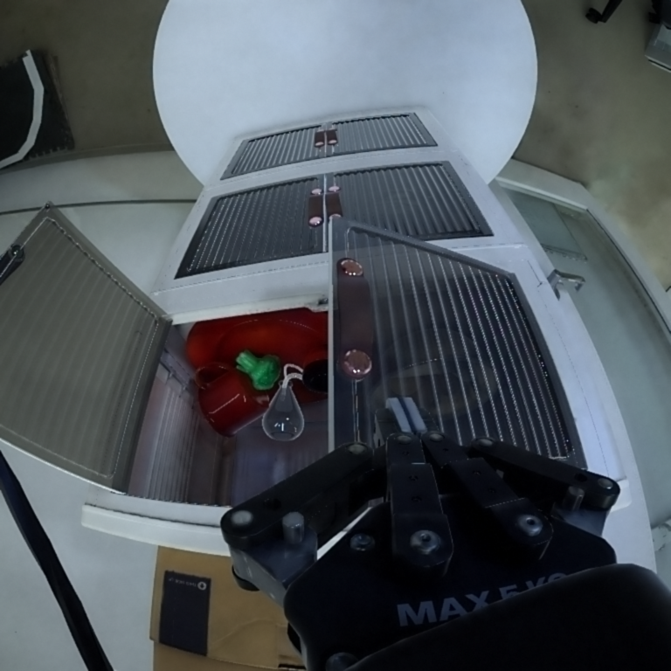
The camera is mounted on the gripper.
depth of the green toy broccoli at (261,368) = 45 cm
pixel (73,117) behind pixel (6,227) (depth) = 25 cm
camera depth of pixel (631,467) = 50 cm
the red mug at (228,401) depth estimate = 44 cm
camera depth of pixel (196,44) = 52 cm
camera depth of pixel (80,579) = 38 cm
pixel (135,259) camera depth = 84 cm
